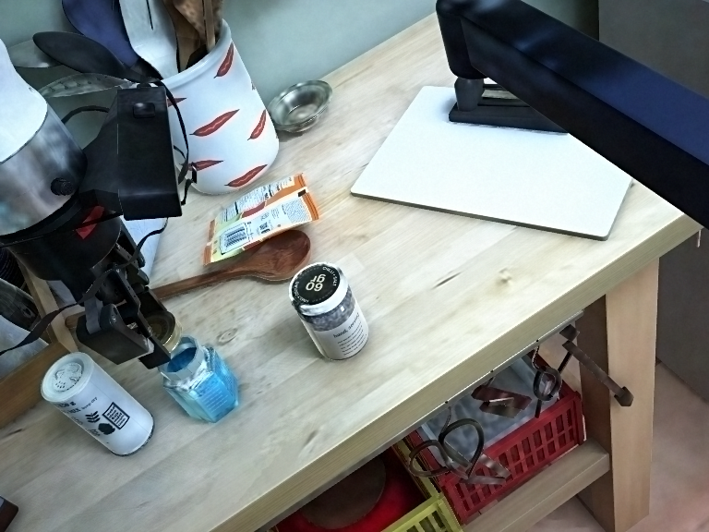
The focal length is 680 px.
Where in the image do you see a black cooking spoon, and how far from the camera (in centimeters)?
(92,52), 75.2 centimeters

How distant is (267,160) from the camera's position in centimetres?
87.5

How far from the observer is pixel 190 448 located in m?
0.643

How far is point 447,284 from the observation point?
0.676 m

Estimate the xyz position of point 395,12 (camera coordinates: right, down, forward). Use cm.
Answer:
(6.0, -36.9, 99.2)

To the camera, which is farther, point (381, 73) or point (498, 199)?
point (381, 73)

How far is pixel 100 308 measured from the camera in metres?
0.490

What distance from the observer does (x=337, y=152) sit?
865 millimetres

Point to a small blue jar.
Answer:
[198,372]

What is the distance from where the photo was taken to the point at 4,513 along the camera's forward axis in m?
0.639

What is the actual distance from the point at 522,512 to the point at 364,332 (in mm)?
569

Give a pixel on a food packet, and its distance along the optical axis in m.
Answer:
(258, 223), 0.763 m

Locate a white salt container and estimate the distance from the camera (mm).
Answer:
(90,385), 591 mm

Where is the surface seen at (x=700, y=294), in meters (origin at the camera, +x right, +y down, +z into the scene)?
(0.634, 0.052, 1.248)

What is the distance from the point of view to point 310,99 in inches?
37.22

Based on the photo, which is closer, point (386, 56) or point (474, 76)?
point (474, 76)

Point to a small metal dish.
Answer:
[289, 112]

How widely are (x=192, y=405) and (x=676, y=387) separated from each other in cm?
121.4

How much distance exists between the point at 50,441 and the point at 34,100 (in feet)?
1.351

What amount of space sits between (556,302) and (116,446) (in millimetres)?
434

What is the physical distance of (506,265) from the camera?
670mm

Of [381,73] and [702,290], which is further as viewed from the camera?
[702,290]
